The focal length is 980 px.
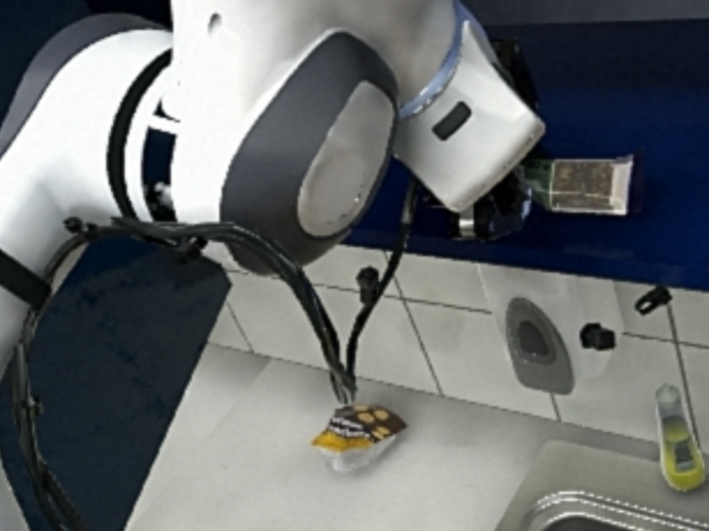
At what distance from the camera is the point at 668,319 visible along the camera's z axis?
114.2cm

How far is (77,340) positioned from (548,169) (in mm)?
340

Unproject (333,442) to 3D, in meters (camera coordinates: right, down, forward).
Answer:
(-0.029, 0.258, 1.460)

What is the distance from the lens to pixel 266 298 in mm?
1618

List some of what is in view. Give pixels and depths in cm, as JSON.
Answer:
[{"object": "granola bar", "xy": [599, 183], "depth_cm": 64.3}, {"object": "dispenser", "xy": [550, 372], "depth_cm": 114.9}, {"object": "yellow soap bottle", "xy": [682, 469], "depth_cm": 120.8}]

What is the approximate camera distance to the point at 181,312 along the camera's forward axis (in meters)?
0.807

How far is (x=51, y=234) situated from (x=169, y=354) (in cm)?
32.4

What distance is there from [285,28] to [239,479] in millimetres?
1228

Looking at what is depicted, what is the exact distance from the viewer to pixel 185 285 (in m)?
0.820

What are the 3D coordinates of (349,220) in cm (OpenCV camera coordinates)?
(-0.2, -2.0, 43.4)

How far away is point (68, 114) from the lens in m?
0.449

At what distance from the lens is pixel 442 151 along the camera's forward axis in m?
0.480

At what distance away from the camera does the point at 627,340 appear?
120.6cm

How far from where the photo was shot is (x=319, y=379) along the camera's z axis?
165.3 centimetres
